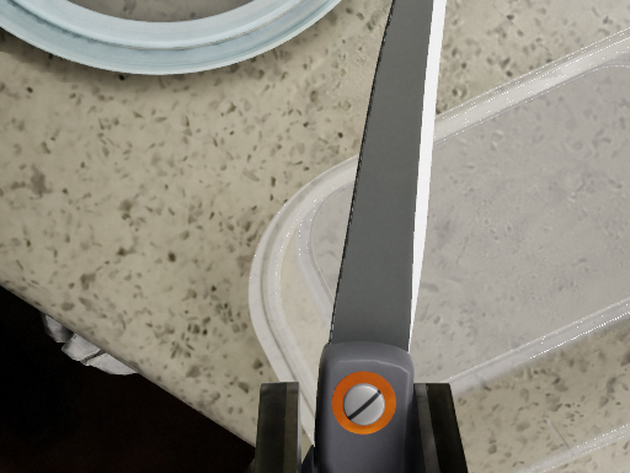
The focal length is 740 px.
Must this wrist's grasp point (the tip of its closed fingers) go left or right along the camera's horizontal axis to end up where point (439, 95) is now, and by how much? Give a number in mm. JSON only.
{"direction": "right", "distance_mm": 40}

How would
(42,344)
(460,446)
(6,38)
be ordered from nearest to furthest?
(460,446)
(6,38)
(42,344)

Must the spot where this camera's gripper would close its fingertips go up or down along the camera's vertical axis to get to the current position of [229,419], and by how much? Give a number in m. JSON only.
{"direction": "down", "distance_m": 0.042}

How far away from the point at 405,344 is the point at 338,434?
2.1 centimetres

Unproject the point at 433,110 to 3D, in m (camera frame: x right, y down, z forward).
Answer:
(0.021, -0.022, 0.132)

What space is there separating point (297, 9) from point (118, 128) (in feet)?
0.26

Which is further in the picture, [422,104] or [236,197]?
[236,197]

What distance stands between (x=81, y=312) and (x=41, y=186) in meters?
0.05

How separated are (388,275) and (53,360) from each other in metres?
1.17

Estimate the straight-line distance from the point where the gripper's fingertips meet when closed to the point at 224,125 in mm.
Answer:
163

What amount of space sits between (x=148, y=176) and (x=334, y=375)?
171mm

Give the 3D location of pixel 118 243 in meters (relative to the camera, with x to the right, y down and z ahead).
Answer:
(-0.077, 0.003, 0.290)

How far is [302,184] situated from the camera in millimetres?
289

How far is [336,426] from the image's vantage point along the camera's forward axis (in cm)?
13.6

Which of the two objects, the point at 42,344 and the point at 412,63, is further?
the point at 42,344

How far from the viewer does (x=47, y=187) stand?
0.28m

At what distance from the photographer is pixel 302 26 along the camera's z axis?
260mm

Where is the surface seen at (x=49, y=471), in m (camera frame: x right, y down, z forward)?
(-0.445, 0.394, 1.248)

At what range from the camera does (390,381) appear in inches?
5.28

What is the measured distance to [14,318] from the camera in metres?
1.18

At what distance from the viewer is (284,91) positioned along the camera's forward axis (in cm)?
28.0

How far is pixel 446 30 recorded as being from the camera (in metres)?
0.28

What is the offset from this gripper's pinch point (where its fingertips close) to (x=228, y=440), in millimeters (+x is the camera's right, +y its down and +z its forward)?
(-154, 308, 1107)

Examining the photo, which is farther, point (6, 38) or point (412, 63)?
point (6, 38)

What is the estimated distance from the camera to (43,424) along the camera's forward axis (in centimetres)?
117.6

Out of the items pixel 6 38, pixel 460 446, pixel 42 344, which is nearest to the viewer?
pixel 460 446

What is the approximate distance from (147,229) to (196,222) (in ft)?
0.06
